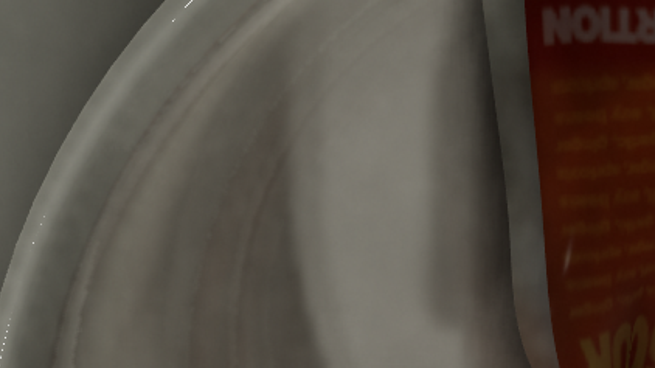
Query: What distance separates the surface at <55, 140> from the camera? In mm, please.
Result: Close to 189 mm.
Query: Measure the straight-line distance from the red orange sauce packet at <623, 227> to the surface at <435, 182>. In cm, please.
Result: Straight line: 1.9 cm.
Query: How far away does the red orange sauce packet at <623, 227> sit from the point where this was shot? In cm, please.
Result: 18.1 cm from the camera.
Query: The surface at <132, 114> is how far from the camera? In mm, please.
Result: 135 mm from the camera.
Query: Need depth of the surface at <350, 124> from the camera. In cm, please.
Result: 18.4 cm or so.
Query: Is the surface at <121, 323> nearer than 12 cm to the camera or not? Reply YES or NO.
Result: NO
